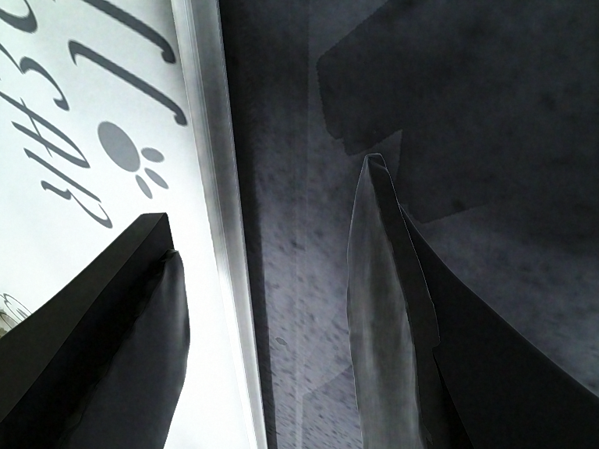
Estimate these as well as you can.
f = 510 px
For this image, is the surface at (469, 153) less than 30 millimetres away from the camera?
No

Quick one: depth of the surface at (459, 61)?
70 millimetres

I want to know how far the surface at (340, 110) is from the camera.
85 millimetres

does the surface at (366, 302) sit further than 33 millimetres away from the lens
Yes

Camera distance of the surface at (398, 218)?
60 millimetres

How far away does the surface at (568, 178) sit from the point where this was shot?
72 millimetres

